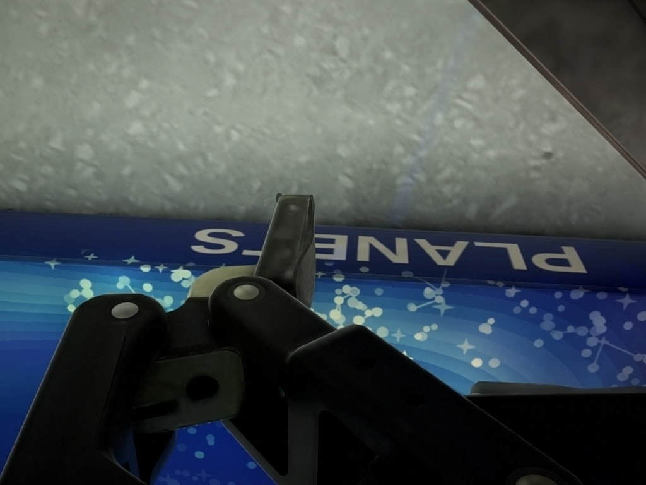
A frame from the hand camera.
Input: Tell me the distance from the viewpoint to the spot at <528, 2>.
Output: Close to 901 millimeters.
Input: If I'm looking through this camera, how far away is the spot at <45, 419>?
Output: Maybe 89 millimeters.
Input: Find the depth of the spot at <28, 98>.
Output: That's 211 millimeters.
Input: Okay, the spot at <610, 244> versus the spot at <280, 323>: which one's closer to the camera?
Output: The spot at <280, 323> is in front.
Input: Could you work out the distance between the spot at <280, 323> and the spot at <28, 98>?
Output: ~140 millimeters
Input: Is the spot at <190, 429> out past 400 millimeters from the camera? Write 1 for yes and 0 for no.
Output: 0
Input: Where along the depth axis is the spot at <48, 249>, counting from the camera?
Output: The spot at <48, 249> sits about 201 millimeters away.
